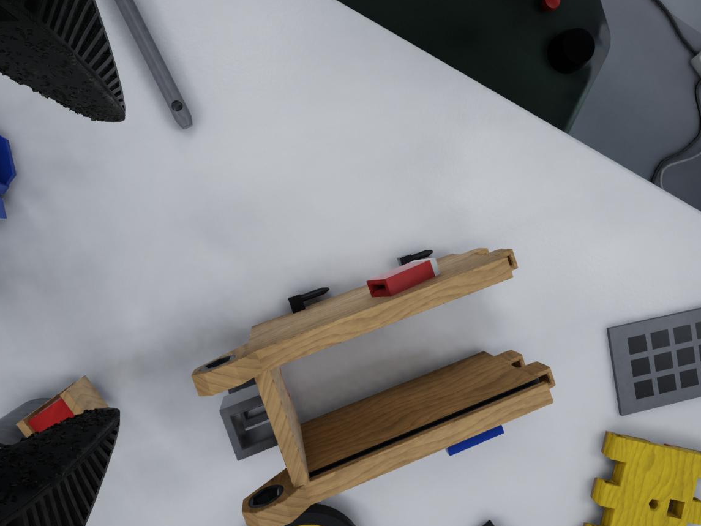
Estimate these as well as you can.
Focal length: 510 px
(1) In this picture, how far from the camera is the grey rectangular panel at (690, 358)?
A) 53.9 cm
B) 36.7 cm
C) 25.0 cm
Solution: B
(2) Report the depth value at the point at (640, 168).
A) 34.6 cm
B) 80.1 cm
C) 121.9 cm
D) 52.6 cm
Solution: C
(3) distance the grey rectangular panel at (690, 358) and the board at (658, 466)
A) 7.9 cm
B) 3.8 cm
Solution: A
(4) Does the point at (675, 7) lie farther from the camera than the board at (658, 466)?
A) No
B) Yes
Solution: B
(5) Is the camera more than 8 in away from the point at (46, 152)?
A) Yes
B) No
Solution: A
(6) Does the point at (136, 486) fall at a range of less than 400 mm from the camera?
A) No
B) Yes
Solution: B
